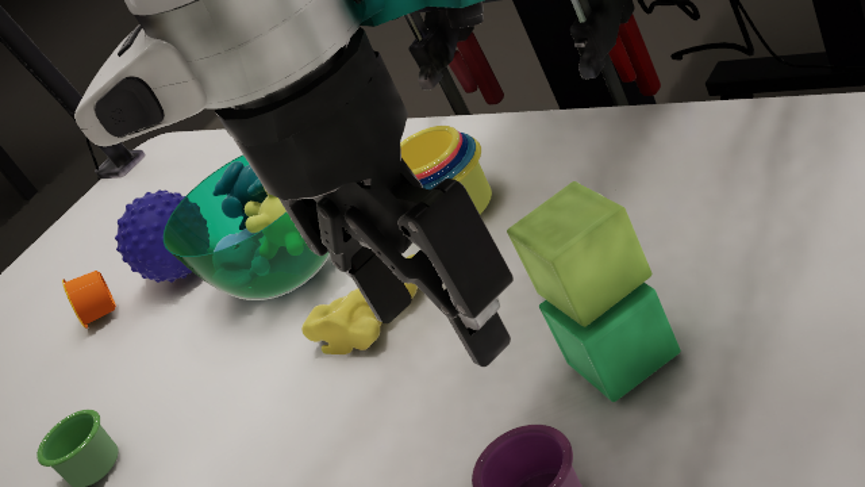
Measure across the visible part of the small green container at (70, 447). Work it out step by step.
True size ≈ 4.6 cm
Edge pixels: (57, 473), (102, 428)
Size in the image = √((102 - 57)² + (473 - 428)²) = 64 px
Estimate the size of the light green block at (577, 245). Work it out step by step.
True size ≈ 7.4 cm
Edge pixels: (545, 201), (618, 301)
Size in the image = √((618 - 545)² + (301 - 201)²) = 124 px
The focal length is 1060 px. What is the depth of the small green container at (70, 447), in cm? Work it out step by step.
Depth = focal length · true size / size in the image = 1060 · 4.6 / 64 = 76.2 cm
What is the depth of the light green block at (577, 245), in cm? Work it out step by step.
Depth = focal length · true size / size in the image = 1060 · 7.4 / 124 = 63.3 cm
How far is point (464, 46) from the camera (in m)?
1.058
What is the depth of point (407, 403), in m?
0.724
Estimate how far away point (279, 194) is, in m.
0.469
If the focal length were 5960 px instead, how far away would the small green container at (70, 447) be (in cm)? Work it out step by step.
Depth = focal length · true size / size in the image = 5960 · 4.6 / 64 = 428.4 cm
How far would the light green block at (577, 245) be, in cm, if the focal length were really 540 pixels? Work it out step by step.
Depth = focal length · true size / size in the image = 540 · 7.4 / 124 = 32.2 cm
